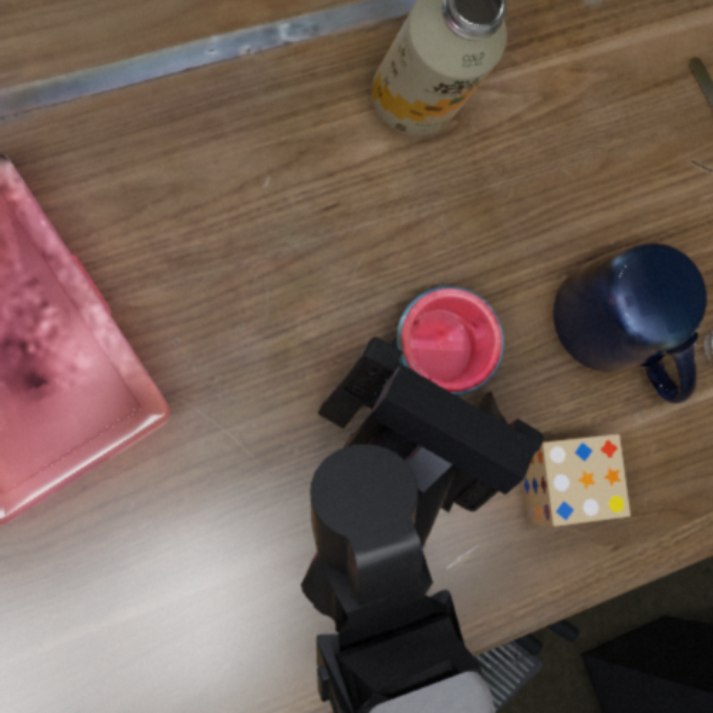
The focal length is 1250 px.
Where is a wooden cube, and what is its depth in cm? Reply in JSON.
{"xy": [570, 469], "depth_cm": 85.2}
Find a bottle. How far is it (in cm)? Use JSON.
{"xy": [416, 95], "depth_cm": 85.1}
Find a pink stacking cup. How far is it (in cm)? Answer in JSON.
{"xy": [460, 343], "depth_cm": 90.2}
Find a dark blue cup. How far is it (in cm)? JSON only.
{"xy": [644, 317], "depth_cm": 83.4}
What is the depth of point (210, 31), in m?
0.908
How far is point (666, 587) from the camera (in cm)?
182.2
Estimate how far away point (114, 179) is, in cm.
87.0
